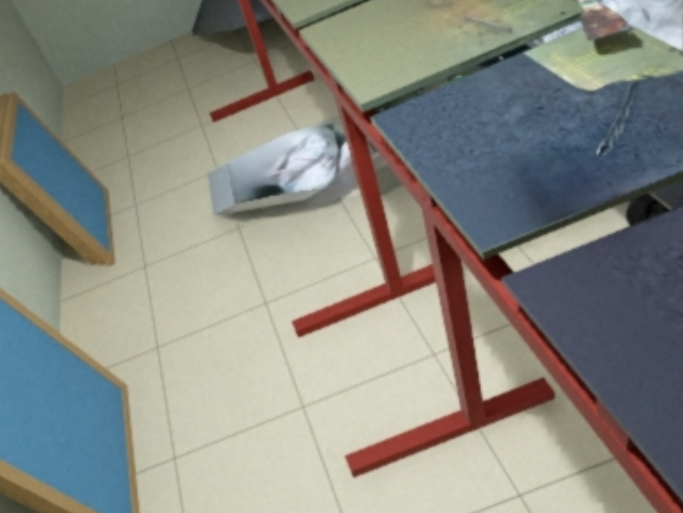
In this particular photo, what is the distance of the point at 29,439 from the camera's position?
4.539ft

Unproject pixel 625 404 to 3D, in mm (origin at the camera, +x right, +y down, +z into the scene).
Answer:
(299, 152, 788)

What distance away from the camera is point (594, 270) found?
905 millimetres

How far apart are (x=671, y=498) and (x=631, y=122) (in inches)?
21.88

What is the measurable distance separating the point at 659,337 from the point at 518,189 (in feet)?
0.939

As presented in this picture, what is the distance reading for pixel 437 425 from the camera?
170.3 cm

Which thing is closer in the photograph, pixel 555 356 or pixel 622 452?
pixel 622 452

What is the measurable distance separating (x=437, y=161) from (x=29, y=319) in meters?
1.187

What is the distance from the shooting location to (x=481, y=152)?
1.088 meters

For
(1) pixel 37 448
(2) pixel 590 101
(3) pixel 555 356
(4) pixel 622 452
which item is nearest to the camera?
(4) pixel 622 452

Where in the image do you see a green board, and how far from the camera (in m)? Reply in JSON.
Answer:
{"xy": [411, 48], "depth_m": 1.343}

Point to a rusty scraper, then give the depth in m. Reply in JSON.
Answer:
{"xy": [609, 22], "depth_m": 1.166}

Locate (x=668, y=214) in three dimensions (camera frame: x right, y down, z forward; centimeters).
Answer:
(42.8, -6.8, 94.2)

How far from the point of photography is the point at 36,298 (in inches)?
80.95

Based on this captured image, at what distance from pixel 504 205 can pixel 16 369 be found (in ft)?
3.925

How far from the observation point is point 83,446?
158.5 centimetres

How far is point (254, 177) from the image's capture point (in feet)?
7.314

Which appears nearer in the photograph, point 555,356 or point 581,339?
point 581,339

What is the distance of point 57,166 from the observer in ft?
7.403
